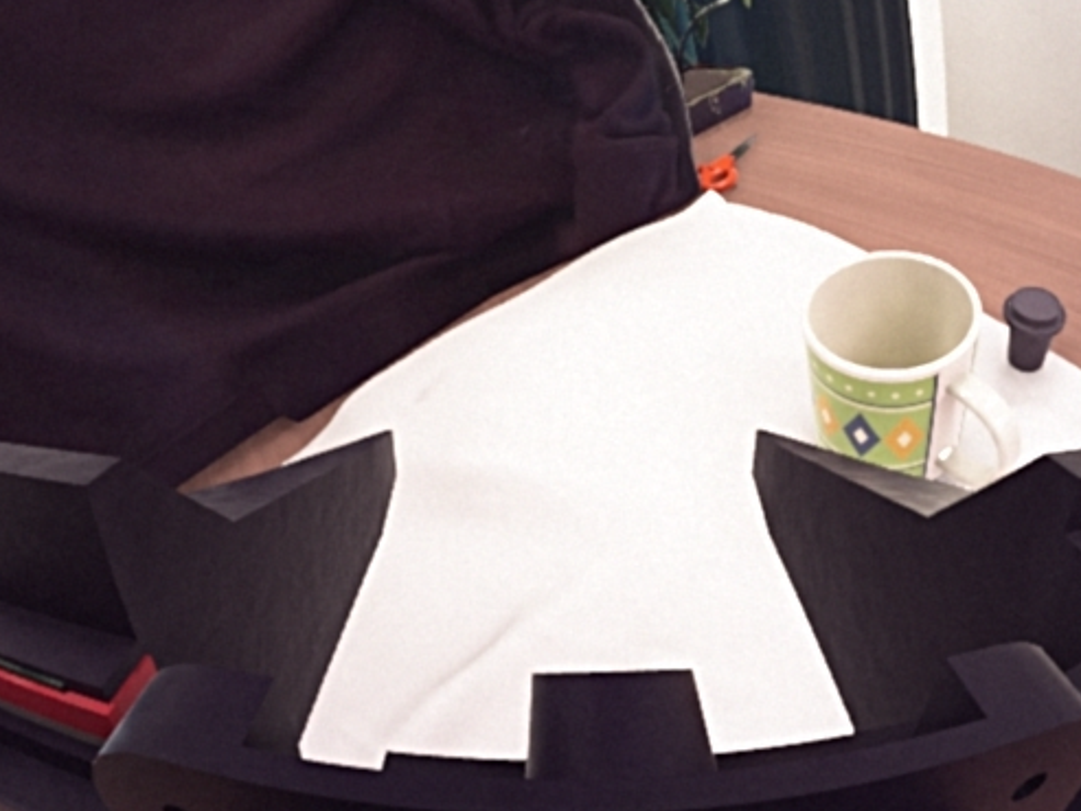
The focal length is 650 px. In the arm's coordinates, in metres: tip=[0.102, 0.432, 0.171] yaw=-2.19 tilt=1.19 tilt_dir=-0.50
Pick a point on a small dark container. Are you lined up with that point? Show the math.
Small dark container: pixel (1027, 356)
Where the gripper would land if it went straight down: (690, 721)
Error right in the image ≈ 0.211 m
Error up in the image ≈ 0.135 m
Image right, in the arm's axes = (cos(yaw), sin(yaw)) = (cos(-2.19), sin(-2.19)) = (-0.580, -0.814)
Image up, in the arm's axes = (-sin(yaw), cos(yaw)) = (0.814, -0.580)
Move = error right * image right + error up * image up = 0.211 * (-0.580, -0.814) + 0.135 * (0.814, -0.580) = (-0.012, -0.250) m
Goal = tip + move = (0.102, 0.432) + (-0.012, -0.250) = (0.090, 0.182) m
Distance to move = sqrt((-0.012)^2 + (-0.250)^2) = 0.250 m
Lined up (within 0.02 m)? 0.250 >= 0.02, so no
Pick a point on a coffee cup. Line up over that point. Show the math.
Coffee cup: pixel (900, 393)
Where the gripper would land if it went straight down: (690, 721)
Error right in the image ≈ 0.107 m
Error up in the image ≈ 0.085 m
Image right, in the arm's axes = (cos(yaw), sin(yaw)) = (cos(-2.19), sin(-2.19)) = (-0.580, -0.814)
Image up, in the arm's axes = (-sin(yaw), cos(yaw)) = (0.814, -0.580)
Move = error right * image right + error up * image up = 0.107 * (-0.580, -0.814) + 0.085 * (0.814, -0.580) = (0.007, -0.136) m
Goal = tip + move = (0.102, 0.432) + (0.007, -0.136) = (0.109, 0.296) m
Distance to move = sqrt(0.007^2 + (-0.136)^2) = 0.136 m
Lined up before the move (within 0.02 m)? 0.136 >= 0.02, so no
